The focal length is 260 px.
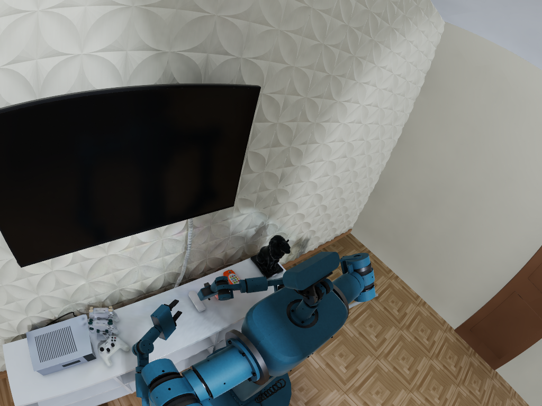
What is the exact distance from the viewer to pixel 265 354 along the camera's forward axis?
0.570 m

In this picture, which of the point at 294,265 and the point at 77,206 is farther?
the point at 294,265

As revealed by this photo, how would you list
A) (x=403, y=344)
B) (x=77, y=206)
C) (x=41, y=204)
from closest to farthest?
(x=41, y=204) → (x=77, y=206) → (x=403, y=344)

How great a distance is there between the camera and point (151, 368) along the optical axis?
1.628 feet

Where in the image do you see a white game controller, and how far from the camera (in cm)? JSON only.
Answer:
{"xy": [95, 327], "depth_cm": 93.9}

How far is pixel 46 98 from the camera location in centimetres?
44.6

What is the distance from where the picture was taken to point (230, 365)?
0.543 metres

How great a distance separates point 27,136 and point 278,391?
1.632m

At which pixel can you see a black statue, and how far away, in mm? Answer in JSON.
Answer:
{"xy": [277, 249], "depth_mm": 1465}

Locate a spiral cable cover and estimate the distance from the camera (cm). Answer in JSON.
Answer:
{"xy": [190, 239], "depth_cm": 126.1}

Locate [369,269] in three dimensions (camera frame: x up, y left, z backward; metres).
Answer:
(-0.251, -0.372, -0.916)

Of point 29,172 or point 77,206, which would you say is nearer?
point 29,172

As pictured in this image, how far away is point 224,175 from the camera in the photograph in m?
1.034

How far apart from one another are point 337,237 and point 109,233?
2.446 meters

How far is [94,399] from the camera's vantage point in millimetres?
1003

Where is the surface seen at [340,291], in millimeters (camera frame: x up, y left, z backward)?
(-277, -216, -766)

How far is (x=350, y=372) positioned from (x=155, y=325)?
1.543 metres

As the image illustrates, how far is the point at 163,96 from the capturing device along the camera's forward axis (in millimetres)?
669

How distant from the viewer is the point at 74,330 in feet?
2.904

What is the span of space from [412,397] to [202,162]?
233.2 centimetres
